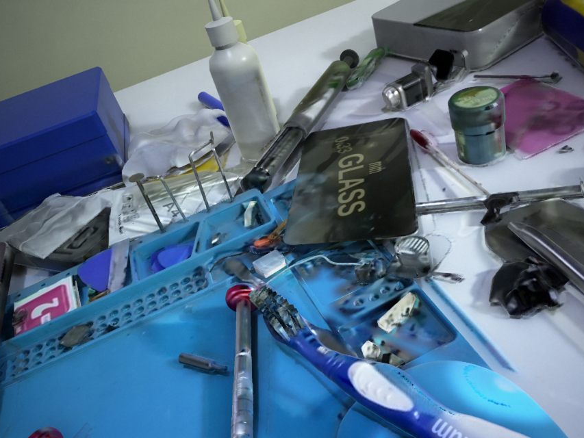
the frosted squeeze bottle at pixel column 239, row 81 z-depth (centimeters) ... 37.2
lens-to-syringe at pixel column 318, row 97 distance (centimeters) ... 42.9
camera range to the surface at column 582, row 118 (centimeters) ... 33.1
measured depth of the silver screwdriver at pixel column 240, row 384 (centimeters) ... 22.5
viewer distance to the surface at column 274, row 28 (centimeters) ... 70.3
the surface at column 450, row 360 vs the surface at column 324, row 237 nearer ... surface at column 450, row 360
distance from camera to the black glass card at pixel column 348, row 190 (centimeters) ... 32.6
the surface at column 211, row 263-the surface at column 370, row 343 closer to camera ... surface at column 370, row 343
